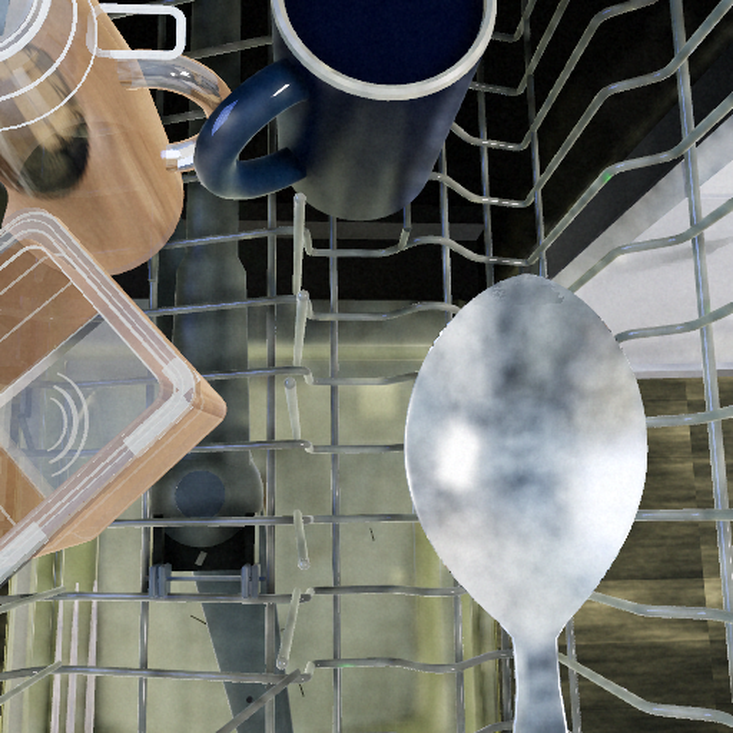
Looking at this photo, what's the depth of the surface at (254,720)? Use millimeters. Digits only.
381
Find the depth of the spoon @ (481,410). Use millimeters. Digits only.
141
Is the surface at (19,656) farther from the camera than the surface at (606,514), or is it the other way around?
surface at (19,656)
